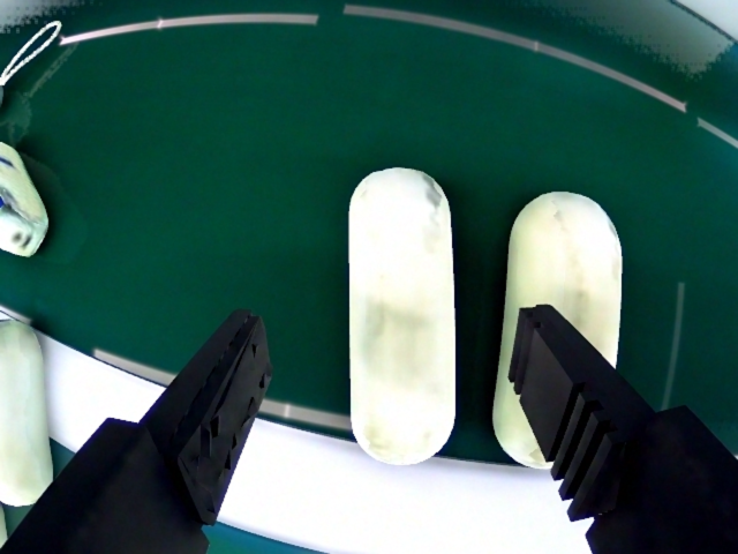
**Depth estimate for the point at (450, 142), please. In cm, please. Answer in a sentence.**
Looking through the camera, the point at (450, 142) is about 14 centimetres away.

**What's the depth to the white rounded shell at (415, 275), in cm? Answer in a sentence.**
The distance between the lens and the white rounded shell at (415, 275) is 9 centimetres.

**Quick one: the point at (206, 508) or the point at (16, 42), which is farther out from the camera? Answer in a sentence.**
When the point at (16, 42) and the point at (206, 508) are compared by camera distance, the farther is the point at (16, 42).

